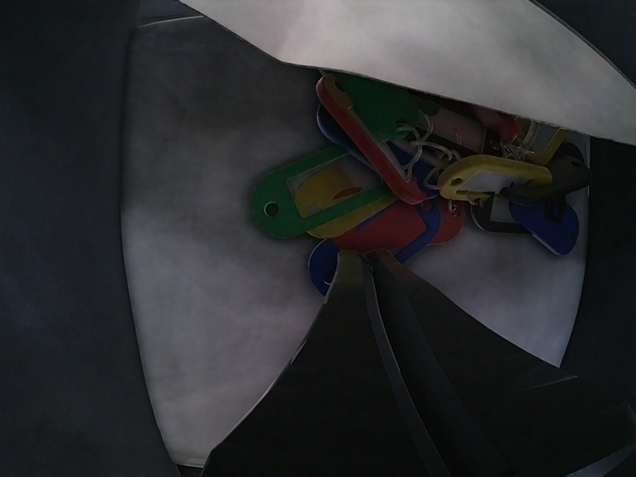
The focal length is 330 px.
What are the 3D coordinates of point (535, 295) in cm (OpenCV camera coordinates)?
(8.8, 2.3, 11.1)

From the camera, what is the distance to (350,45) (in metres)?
0.06

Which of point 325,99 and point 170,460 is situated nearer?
point 325,99

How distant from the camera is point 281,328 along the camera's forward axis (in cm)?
10.2

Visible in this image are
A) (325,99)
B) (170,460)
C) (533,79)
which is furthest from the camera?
(170,460)

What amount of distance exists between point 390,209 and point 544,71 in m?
0.06

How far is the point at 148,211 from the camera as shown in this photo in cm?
9.7

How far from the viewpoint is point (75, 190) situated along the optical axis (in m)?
0.07

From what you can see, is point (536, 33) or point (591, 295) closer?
point (536, 33)

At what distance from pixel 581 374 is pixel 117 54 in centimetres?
22.8

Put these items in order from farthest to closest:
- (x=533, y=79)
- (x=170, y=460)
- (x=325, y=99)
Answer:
(x=170, y=460) > (x=325, y=99) > (x=533, y=79)

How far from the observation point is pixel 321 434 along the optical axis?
0.03m

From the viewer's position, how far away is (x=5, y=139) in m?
0.05

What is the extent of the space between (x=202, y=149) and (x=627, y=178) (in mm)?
171

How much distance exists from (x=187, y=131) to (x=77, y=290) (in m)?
0.06

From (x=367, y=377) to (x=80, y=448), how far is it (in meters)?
0.11

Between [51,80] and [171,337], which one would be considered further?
[171,337]

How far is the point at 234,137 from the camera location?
9.7 cm

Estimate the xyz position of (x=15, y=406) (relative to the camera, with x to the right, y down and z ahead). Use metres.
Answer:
(-0.086, 0.048, 0.056)

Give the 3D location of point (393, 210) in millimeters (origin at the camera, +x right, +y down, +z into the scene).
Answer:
(23, -9, 99)

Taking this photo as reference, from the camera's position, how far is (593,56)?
0.06 m

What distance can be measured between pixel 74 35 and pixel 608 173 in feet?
0.69

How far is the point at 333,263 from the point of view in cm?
9.8
